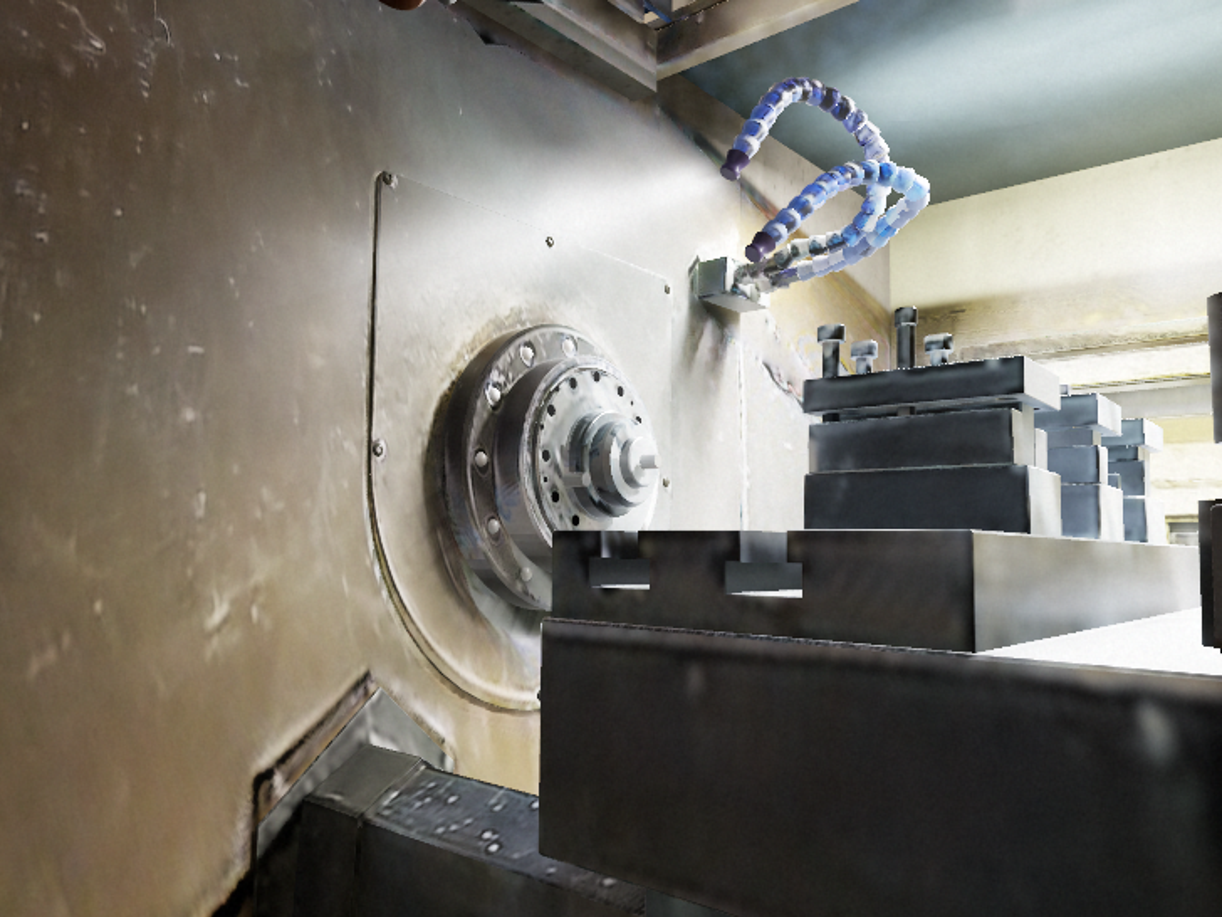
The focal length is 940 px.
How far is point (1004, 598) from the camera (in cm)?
23.9
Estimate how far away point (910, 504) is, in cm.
41.1
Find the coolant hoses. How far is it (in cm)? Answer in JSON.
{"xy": [774, 272], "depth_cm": 78.7}
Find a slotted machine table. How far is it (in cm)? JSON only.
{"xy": [992, 568], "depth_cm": 23.3}
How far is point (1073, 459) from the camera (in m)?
0.477
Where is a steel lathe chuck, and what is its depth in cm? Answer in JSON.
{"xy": [576, 419], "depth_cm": 61.2}
